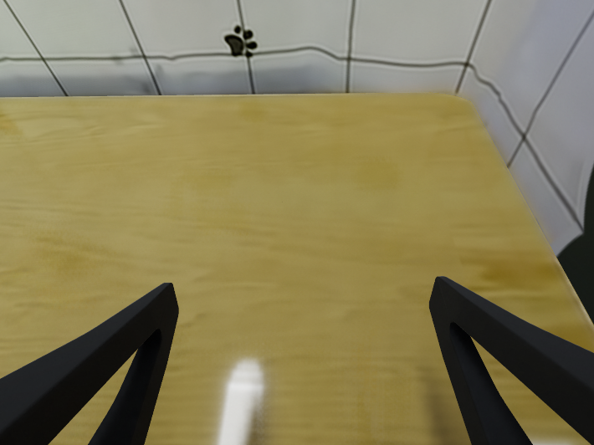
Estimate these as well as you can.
<question>Advance the TCP 10 cm along its approach direction: would it remain short of pixel 289,115?</question>
<answer>Yes</answer>
<question>Pixel 71,218, left or right of the fingertips, and how much, in centimetres? A rough figure will do.</question>
<answer>Left 19 cm</answer>
<question>Break down the path from the hand to pixel 23,338 into its three gripper-frame parts. Report lengths in centimetres. A rough figure will do.</question>
<answer>Left 18 cm; down 9 cm; forward 6 cm</answer>
<question>Along the gripper's forward direction, how far do the fingertips have left to pixel 71,218, in centimetres? A rough figure will do.</question>
<answer>15 cm</answer>
